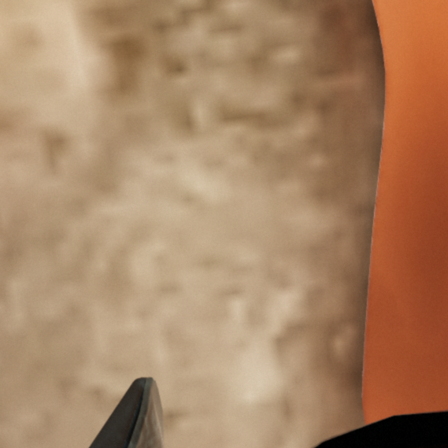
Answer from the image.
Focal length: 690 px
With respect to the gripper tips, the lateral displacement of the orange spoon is 0.02 meters right.
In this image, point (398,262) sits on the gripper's right.
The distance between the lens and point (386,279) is 0.15 meters.
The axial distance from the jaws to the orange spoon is 0.03 meters.
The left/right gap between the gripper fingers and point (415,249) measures 0.02 meters right.
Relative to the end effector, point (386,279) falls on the right.
